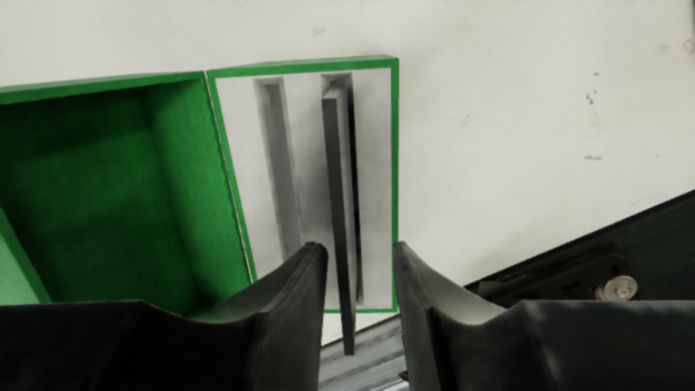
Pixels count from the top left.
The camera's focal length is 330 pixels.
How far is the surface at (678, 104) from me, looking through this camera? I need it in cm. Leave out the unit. 22.7
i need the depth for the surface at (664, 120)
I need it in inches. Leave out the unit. 9.1
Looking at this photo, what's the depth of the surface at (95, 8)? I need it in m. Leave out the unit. 0.218
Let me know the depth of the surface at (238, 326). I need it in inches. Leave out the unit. 2.4
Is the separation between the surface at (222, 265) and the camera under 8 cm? No.
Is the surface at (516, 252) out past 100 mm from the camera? Yes.
